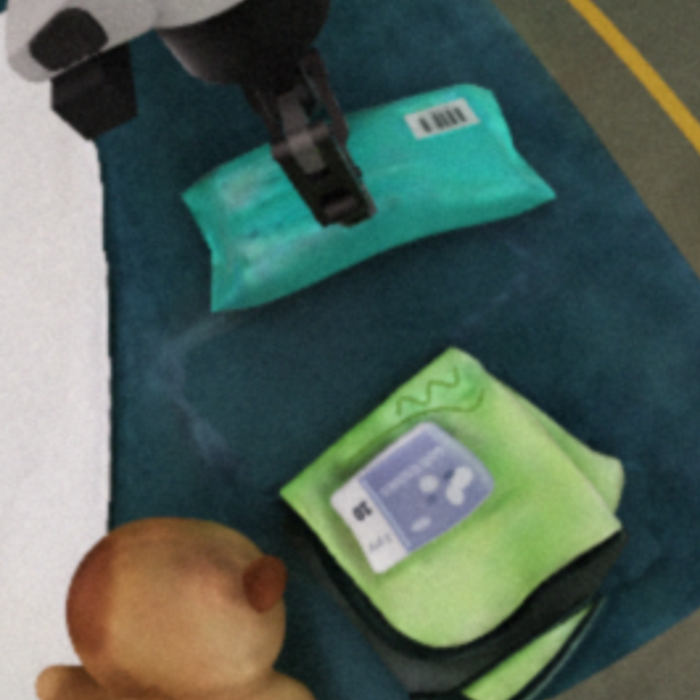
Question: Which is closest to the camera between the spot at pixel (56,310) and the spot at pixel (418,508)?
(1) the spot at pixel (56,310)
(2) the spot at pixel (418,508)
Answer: 2

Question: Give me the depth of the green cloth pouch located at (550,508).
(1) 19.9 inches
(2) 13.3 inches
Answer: 2

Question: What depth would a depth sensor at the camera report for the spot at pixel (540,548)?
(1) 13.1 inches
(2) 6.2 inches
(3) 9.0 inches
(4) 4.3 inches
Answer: 1

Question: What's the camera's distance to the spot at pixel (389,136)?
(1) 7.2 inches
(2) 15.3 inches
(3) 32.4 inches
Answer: 2

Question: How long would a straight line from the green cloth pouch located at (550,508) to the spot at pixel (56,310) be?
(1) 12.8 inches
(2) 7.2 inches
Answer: 1

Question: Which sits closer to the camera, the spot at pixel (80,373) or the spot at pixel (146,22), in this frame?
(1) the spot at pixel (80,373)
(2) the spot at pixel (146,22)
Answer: 2

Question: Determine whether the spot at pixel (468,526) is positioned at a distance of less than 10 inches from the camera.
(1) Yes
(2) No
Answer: 2

